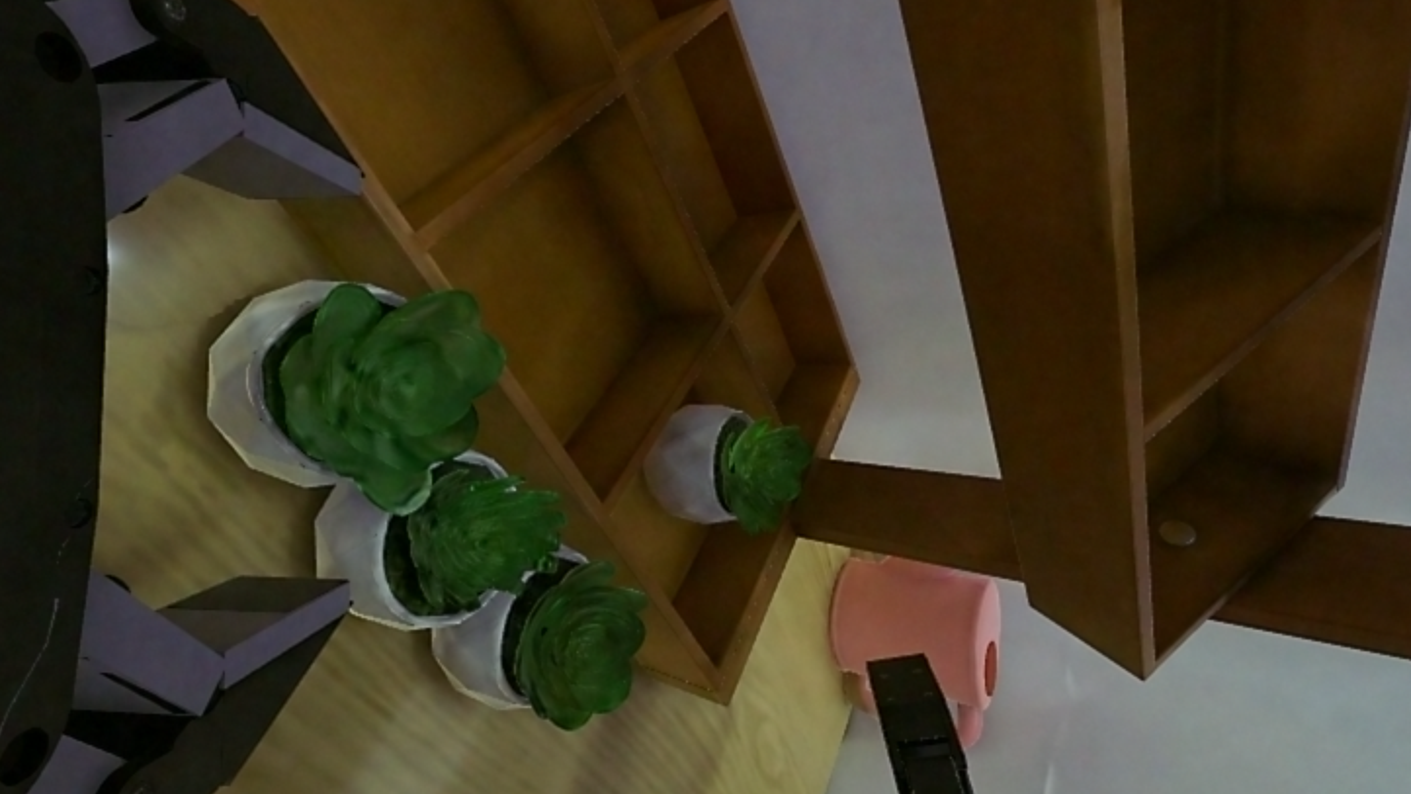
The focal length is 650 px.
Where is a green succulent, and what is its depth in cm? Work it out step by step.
Location: (718, 482)
Edges: (712, 522), (739, 410)
Size in pixels = √((739 − 712)² + (522 − 410)²) = 115 px
Real size ≈ 6.1 cm
Distance from the camera = focal length × real size ÷ size in pixels = 650 × 6.1 ÷ 115 = 34.5 cm
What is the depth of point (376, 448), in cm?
18.2
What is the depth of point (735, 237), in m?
0.419
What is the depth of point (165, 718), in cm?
10.2
